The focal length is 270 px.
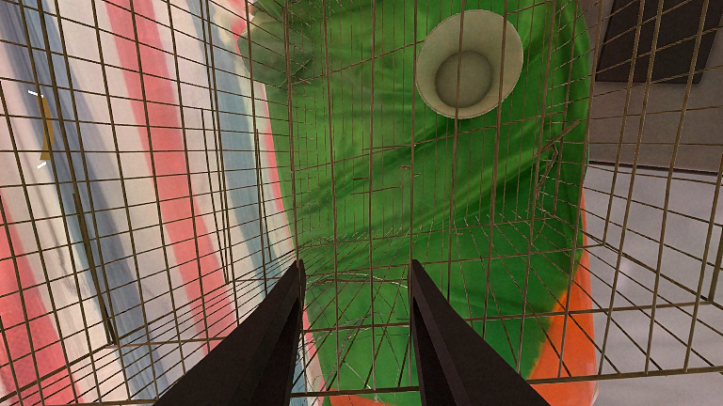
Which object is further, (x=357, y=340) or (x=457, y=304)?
(x=357, y=340)

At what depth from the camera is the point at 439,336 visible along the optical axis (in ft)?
0.254

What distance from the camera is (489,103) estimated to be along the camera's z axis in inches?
9.68

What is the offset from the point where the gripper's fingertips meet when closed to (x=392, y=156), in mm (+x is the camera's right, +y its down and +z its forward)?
(49, -100, 299)

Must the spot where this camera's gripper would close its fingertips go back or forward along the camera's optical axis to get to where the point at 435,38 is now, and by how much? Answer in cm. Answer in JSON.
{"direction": "forward", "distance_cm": 12.3}

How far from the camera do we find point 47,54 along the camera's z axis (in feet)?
0.510

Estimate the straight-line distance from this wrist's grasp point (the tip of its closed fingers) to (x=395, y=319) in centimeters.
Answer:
39.4

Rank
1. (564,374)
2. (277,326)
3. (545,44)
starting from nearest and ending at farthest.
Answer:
(277,326)
(545,44)
(564,374)

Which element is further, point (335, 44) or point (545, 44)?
point (335, 44)

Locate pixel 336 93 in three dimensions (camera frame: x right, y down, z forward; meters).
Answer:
(-0.040, -0.174, 0.433)

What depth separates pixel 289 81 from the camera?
0.097m

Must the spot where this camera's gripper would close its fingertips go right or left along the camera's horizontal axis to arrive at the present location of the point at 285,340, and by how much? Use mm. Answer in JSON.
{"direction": "left", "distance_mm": 26}

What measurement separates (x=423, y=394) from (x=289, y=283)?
0.063 m

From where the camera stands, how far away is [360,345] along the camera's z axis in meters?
0.499

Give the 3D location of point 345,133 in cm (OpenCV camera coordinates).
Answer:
(-2.5, -11.1, 44.0)

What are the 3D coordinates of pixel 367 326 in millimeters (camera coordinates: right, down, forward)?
(4, 73, 160)

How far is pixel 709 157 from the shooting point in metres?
0.473

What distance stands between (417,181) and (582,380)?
13.05 inches

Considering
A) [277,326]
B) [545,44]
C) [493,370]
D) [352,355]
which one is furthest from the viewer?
[352,355]

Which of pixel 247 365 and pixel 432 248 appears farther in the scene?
pixel 432 248

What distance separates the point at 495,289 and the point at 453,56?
1.091 ft

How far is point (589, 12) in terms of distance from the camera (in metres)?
0.492

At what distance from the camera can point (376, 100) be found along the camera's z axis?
418mm

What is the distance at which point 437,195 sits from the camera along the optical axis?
0.417 metres

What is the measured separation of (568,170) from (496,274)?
0.573 feet

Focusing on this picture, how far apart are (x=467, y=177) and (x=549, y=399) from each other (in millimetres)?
370

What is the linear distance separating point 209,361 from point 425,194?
15.08 inches
